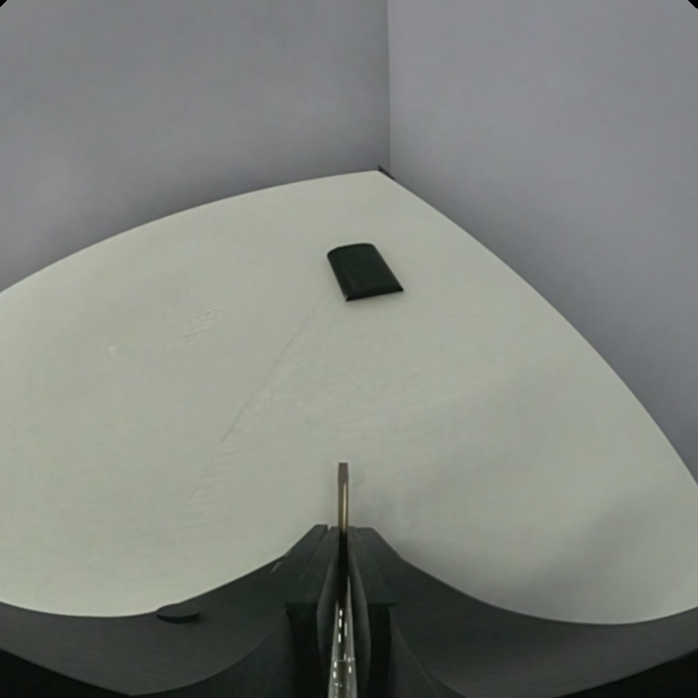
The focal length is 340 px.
I'd like to know which is nearer the camera: pixel x=537, y=317 or pixel x=189, y=419. Reply in plain English. -> Between pixel x=189, y=419 and pixel x=537, y=317, the nearer to the camera turns out to be pixel x=189, y=419.
Need to know if the black battery cover near x=360, y=276 is further from the camera than pixel x=219, y=434. Reply YES or NO. -> YES
Pixel x=656, y=394 or pixel x=683, y=274, farther from camera? Reply in plain English. -> Measured from the camera, the farther of pixel x=656, y=394 and pixel x=683, y=274 is pixel x=656, y=394.
